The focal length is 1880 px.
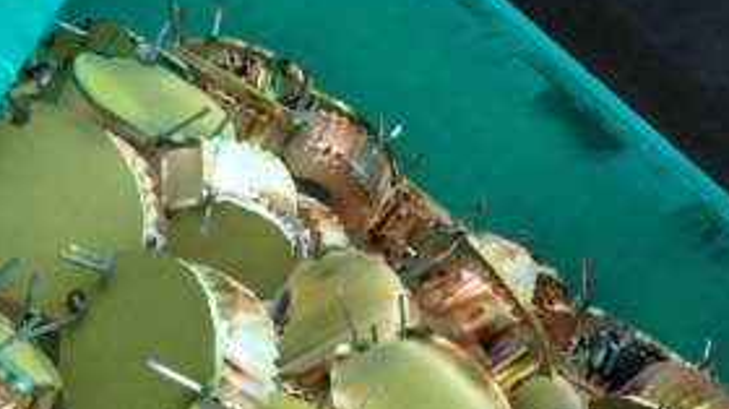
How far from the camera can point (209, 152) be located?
0.980 ft

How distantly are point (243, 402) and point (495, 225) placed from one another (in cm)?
19.2

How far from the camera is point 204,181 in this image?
0.29 m

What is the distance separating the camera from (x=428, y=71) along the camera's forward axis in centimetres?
42.6

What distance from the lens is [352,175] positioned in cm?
38.8

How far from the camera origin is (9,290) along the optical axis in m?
0.28

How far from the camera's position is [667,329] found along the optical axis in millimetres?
451

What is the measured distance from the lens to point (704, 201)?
0.44 meters

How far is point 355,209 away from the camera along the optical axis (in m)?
0.40

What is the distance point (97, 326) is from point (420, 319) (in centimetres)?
7.5

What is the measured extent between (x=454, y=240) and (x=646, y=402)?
0.169 ft

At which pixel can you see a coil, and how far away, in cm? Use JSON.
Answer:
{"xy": [191, 352], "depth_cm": 25.4}

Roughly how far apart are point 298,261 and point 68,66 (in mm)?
60

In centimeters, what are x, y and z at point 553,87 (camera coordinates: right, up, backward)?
(4.2, 2.6, -42.6)

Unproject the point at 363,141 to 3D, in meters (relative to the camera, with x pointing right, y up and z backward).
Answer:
(0.000, 0.013, -0.391)
